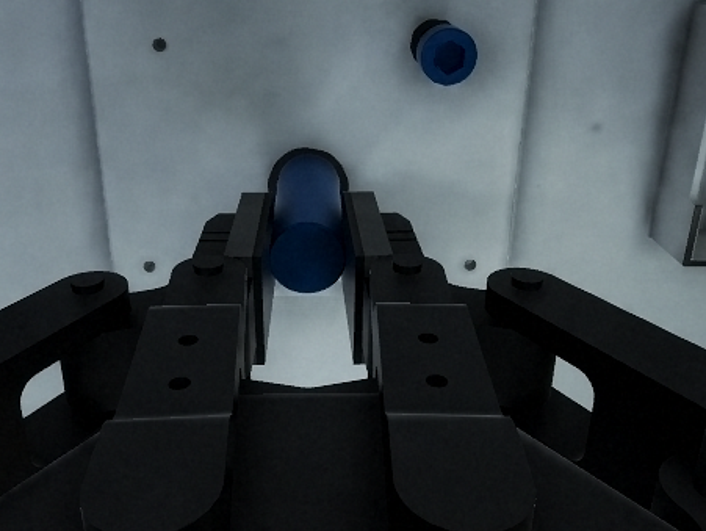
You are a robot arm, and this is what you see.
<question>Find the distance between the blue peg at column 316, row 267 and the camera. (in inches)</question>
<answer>approximately 5.8 in</answer>
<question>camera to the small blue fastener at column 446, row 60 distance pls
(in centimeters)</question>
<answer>approximately 16.5 cm</answer>
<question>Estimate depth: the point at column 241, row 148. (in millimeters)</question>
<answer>approximately 185 mm</answer>
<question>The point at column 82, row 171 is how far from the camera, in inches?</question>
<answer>approximately 7.6 in</answer>
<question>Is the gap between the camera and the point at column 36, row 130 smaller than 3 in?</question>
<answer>nope</answer>
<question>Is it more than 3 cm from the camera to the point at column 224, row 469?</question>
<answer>yep</answer>
